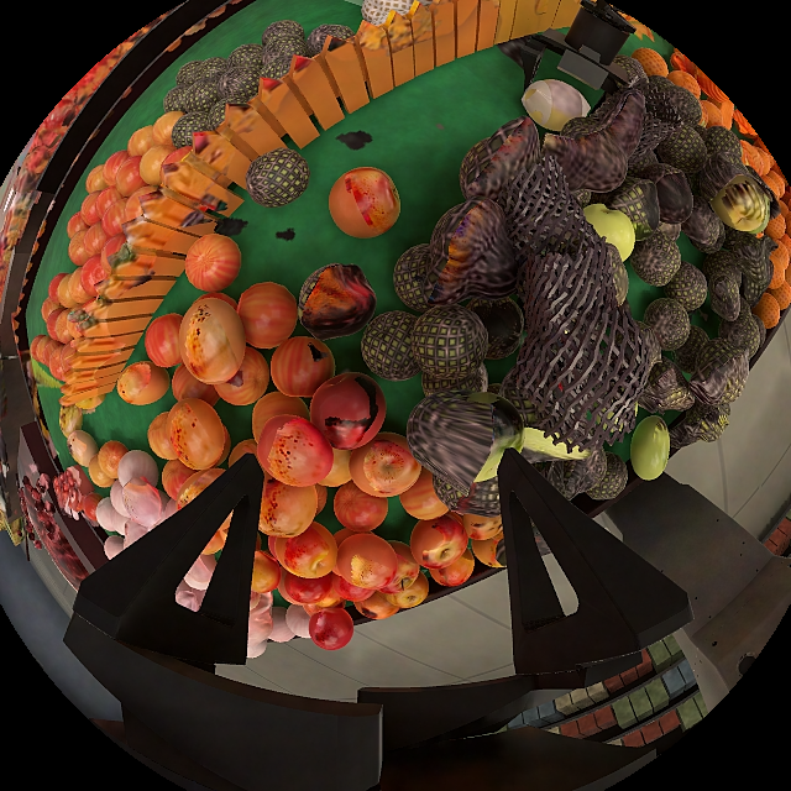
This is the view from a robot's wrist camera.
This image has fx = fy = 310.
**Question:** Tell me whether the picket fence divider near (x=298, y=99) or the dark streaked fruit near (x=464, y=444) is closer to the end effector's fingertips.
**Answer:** The dark streaked fruit

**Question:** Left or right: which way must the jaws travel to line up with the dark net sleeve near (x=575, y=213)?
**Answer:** Right

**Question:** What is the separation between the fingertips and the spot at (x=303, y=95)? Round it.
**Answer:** 37 cm

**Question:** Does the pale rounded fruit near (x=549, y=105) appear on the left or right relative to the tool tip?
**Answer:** Right

